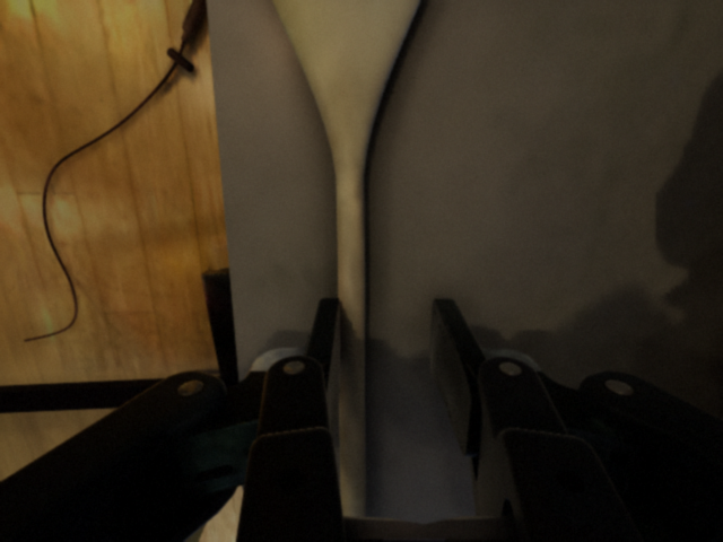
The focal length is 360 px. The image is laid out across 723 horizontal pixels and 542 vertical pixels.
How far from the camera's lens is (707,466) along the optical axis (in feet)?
0.177

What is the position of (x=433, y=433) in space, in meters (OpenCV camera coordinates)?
(0.028, 0.064, 0.143)

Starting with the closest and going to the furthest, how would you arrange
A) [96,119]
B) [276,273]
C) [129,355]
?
[276,273] → [96,119] → [129,355]

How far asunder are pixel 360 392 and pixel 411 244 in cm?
5.3

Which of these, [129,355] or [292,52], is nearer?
[292,52]

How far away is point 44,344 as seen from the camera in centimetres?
97.5

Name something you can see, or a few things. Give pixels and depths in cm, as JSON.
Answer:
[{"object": "wooden spoon", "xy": [357, 44], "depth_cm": 9.3}]

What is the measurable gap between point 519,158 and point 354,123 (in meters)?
0.052

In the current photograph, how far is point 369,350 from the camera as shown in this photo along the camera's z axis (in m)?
0.131

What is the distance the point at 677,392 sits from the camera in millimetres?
137

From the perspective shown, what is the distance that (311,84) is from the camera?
0.096m

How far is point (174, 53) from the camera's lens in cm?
74.6

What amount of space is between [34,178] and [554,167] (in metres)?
1.113

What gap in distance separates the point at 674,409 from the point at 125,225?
1034mm

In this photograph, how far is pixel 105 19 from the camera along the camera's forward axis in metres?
0.746

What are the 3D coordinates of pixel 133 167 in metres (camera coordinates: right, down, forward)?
(-0.525, -0.238, 0.836)

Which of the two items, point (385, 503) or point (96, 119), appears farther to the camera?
point (96, 119)

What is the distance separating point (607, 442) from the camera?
0.217ft
